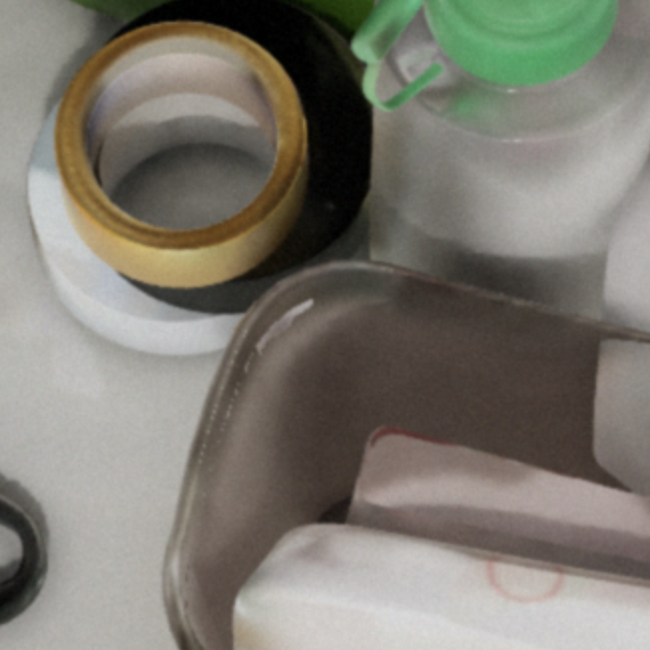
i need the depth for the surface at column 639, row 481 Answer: 4.2 feet
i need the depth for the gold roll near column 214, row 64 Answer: 4.6 feet
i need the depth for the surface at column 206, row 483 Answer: 4.2 feet
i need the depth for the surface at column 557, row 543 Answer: 4.0 feet
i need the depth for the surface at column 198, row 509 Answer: 4.2 feet
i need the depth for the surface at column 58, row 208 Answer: 4.7 feet
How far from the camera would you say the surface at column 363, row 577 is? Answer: 3.9 feet
